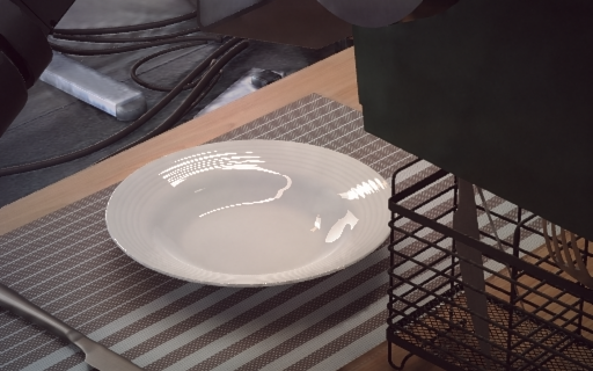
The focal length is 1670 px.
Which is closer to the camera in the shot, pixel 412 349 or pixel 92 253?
pixel 412 349

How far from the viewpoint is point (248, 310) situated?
1157 mm

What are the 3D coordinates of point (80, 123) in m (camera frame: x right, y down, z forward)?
(-0.361, -0.103, 2.789)

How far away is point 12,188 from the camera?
8.522 ft

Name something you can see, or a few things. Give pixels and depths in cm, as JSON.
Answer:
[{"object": "silver fork", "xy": [579, 276], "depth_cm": 92.6}, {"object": "white plate", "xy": [236, 227], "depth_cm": 123.9}, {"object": "black wire cutlery basket", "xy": [433, 177], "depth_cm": 106.0}, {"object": "silver knife", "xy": [102, 356], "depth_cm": 110.1}]

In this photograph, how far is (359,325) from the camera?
3.737ft

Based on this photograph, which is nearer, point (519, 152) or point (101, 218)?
point (519, 152)

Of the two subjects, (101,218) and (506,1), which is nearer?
(506,1)

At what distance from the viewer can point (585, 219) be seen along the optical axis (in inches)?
19.37

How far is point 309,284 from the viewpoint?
118.5 cm

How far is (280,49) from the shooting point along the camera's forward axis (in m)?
3.037

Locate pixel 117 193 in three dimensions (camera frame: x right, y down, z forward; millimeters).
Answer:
(-132, 6, 1228)

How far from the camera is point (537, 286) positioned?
3.296 ft

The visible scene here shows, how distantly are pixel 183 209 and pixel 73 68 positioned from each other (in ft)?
5.556

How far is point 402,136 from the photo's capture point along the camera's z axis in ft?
1.941

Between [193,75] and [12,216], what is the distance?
1.657 meters

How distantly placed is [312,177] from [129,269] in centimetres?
16.0

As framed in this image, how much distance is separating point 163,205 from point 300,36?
241 mm
